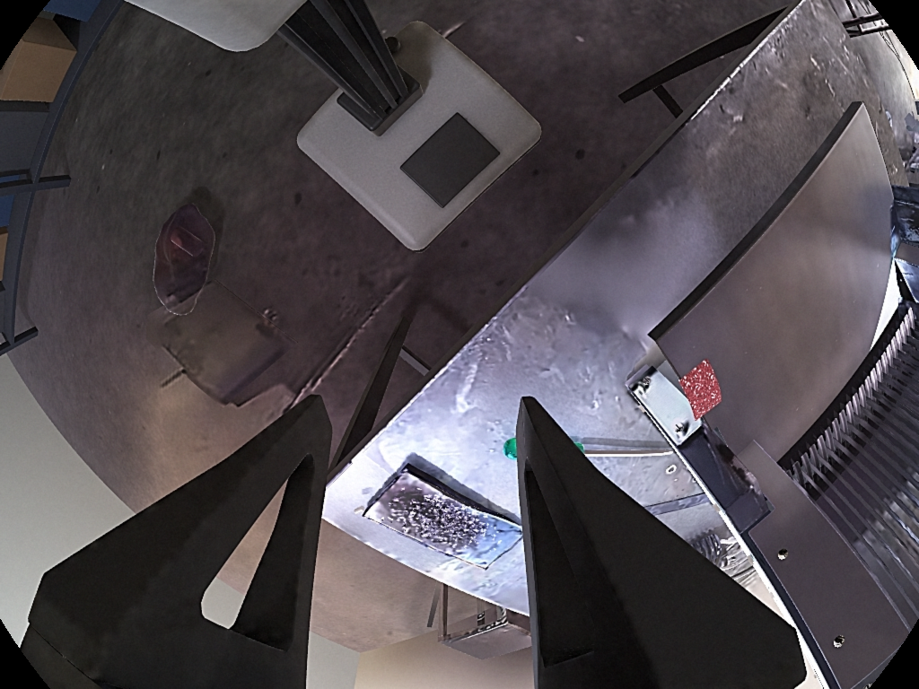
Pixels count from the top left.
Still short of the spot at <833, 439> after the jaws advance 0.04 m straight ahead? Yes
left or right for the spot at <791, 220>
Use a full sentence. The spot at <791, 220> is positioned to the gripper's right.
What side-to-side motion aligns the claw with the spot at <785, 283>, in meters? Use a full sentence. The side-to-side move that centers the gripper on the spot at <785, 283> is 0.246 m right.
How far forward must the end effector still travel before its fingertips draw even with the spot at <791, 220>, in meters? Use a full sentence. In the pointing direction, the distance still to close between the jaws and the spot at <791, 220> is 0.128 m.
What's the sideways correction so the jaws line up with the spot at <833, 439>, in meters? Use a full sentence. The sideways correction needed to align the end effector with the spot at <833, 439> is 0.377 m right.
